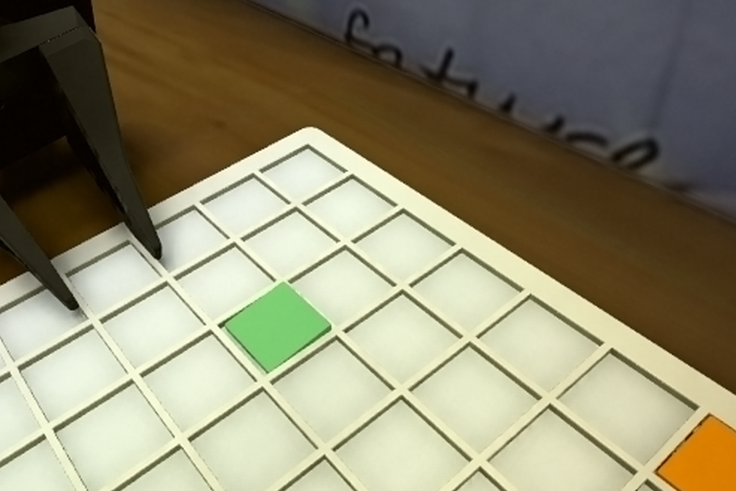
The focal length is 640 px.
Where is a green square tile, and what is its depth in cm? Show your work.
Position in the image: (287, 327)
Edge pixels: (245, 350), (308, 304)
Span in pixels = √((308 − 245)² + (350 − 304)²) = 78 px
Real span ≈ 2.6 cm
Distance from the camera = focal length × real span ÷ span in pixels = 640 × 2.6 ÷ 78 = 21.3 cm
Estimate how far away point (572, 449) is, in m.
0.176
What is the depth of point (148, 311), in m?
0.225
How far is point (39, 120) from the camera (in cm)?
25.3
